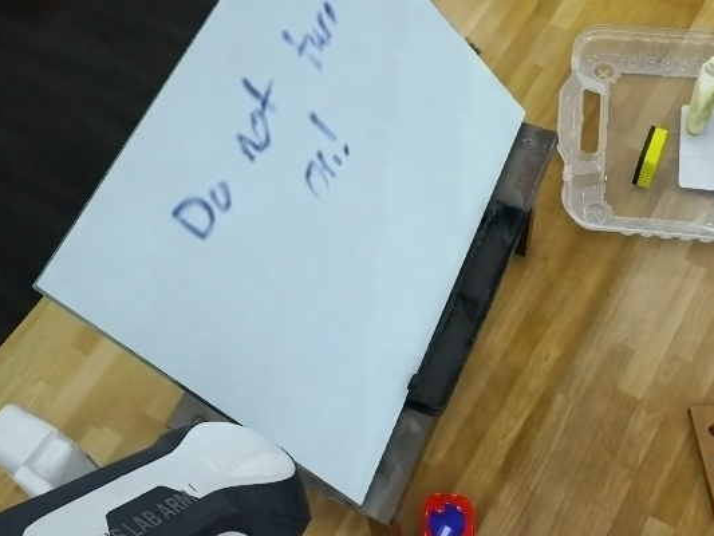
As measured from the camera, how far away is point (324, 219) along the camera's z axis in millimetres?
719

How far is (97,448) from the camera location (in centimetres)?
97.8

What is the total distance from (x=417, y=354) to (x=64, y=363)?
44.5 centimetres

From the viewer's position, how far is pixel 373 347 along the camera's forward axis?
2.432ft

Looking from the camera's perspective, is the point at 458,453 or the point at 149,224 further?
the point at 458,453

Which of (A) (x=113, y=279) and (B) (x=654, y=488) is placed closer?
(A) (x=113, y=279)

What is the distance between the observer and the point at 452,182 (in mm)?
815

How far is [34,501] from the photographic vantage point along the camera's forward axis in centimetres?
41.7

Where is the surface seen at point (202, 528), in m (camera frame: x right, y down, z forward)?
(-0.074, 0.125, 0.457)

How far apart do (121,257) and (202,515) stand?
0.21 meters

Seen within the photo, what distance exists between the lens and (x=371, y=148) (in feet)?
2.48

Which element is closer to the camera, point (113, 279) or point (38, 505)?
point (38, 505)

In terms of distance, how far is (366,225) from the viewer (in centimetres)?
74.6

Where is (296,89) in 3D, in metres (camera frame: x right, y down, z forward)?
(-0.045, -0.134, 0.711)

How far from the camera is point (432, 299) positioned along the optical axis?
2.587 feet

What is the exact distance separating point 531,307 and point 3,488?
1.888 ft

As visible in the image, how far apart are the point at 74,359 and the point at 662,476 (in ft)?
2.04
